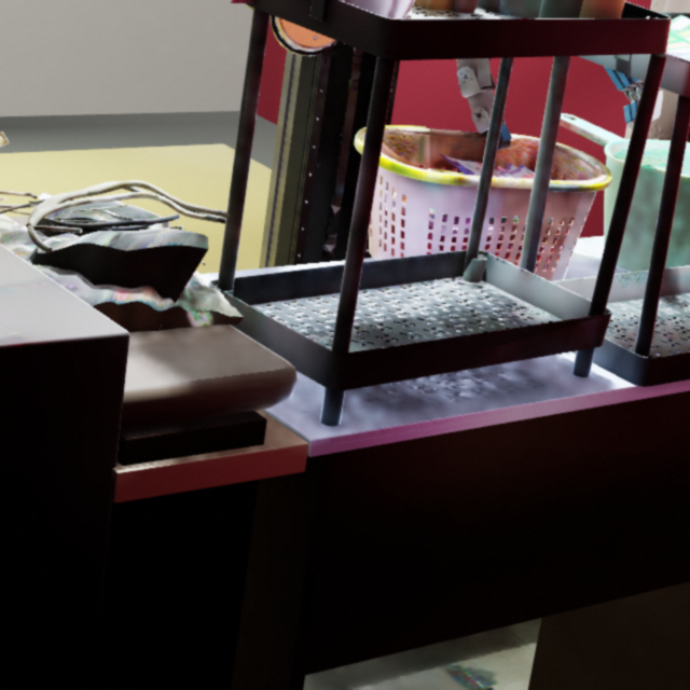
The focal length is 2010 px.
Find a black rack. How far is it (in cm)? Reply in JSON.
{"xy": [343, 306], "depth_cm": 170.1}
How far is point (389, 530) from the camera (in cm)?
185.3
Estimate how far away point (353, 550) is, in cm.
183.2
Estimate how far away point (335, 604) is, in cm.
184.2
